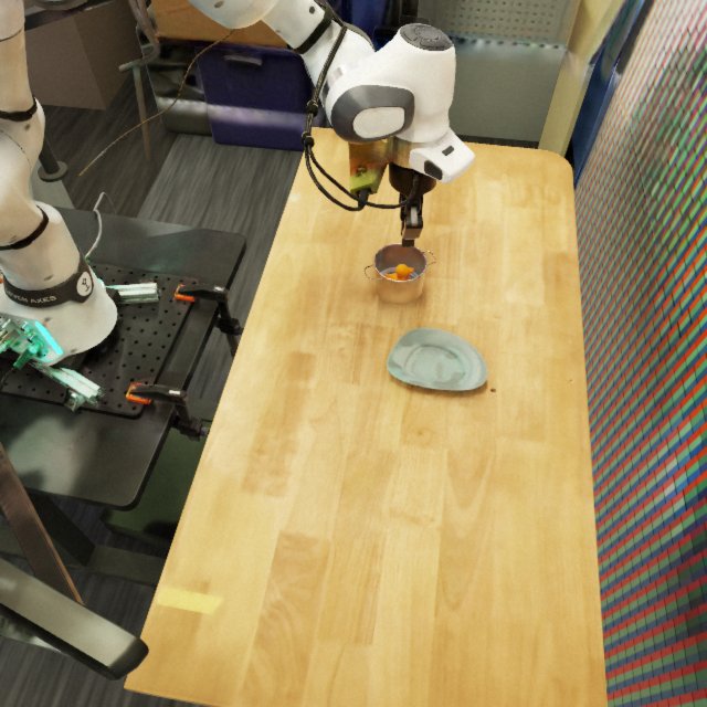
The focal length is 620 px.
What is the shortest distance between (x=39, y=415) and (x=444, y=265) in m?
0.766

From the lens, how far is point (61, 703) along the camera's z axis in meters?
1.420

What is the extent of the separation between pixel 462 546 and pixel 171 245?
80.3cm

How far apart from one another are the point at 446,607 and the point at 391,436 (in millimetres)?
266

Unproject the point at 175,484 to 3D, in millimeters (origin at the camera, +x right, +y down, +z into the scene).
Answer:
(-467, 343, 1634)

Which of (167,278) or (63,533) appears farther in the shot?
(63,533)

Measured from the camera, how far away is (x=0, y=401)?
3.399 feet

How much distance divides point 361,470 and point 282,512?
13.6 centimetres

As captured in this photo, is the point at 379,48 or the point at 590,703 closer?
the point at 590,703

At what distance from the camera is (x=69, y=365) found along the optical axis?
3.334 ft

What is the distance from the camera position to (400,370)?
41.25 inches

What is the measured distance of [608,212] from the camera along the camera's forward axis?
5.680 ft

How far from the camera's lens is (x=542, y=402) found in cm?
103.0

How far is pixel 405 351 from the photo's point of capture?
1072 millimetres

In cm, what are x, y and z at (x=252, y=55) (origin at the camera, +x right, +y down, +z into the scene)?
(-36.6, -107.9, 226.1)

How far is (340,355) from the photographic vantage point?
1085 millimetres

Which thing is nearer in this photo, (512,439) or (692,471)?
(512,439)
